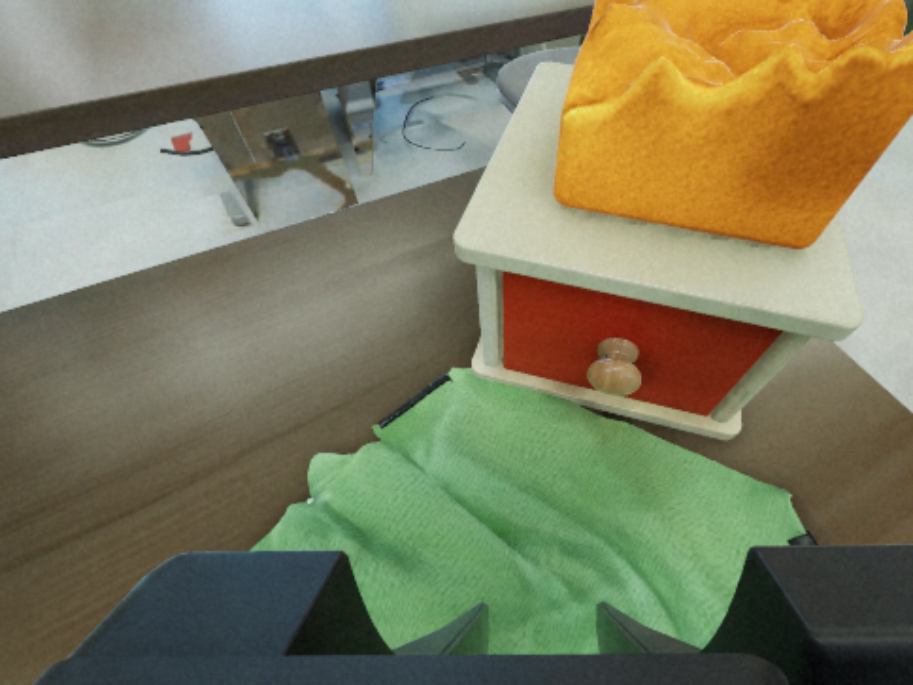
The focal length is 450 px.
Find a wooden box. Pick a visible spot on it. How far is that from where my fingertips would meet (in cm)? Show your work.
Where the fingertips would meet: pixel (542, 614), depth: about 13.9 cm
Wooden box: pixel (681, 323), depth: about 18.2 cm
Ahead = object depth - fingertip depth = 18.2 - 13.9 = 4.3 cm
Right of the fingertips: about 5.8 cm
Down from the fingertips: about -8.8 cm
Distance = sqrt(ahead^2 + right^2 + down^2) = sqrt(4.3^2 + 5.8^2 + (-8.8)^2) = 11.4 cm
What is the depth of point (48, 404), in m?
0.239
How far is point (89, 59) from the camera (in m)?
0.206
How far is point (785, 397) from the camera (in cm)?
25.8
